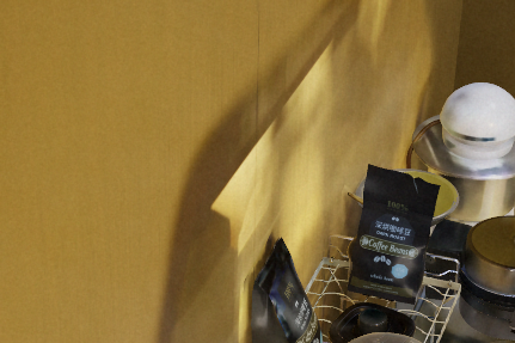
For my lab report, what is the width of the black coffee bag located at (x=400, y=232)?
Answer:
0.12 m
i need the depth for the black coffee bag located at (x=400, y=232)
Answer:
About 2.56 m from the camera.
